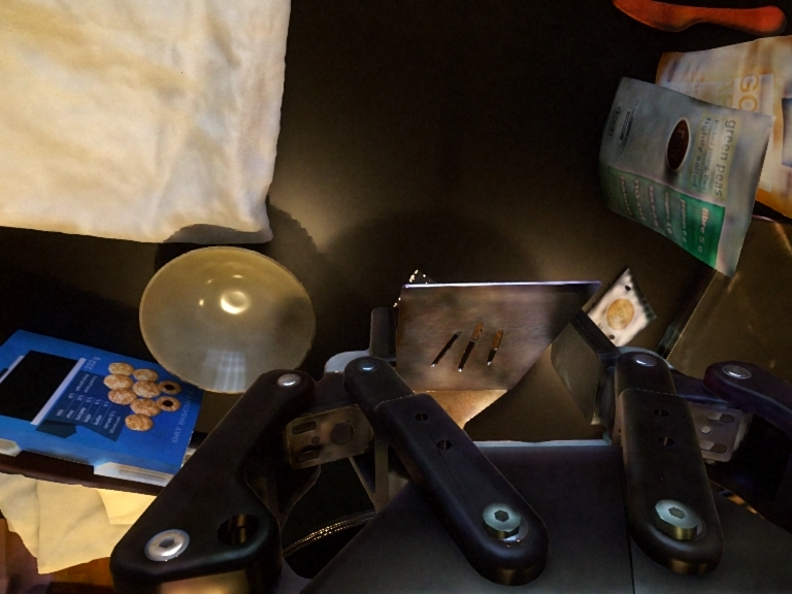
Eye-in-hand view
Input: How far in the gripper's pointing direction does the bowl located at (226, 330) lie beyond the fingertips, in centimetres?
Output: approx. 36.1 cm
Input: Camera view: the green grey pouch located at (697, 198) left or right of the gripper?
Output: right
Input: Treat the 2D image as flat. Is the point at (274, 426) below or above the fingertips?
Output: below
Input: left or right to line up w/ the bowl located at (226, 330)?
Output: left
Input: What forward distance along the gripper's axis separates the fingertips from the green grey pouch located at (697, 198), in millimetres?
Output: approx. 243 mm
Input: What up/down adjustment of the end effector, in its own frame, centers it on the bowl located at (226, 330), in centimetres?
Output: down 17.0 cm
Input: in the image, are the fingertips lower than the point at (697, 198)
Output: yes
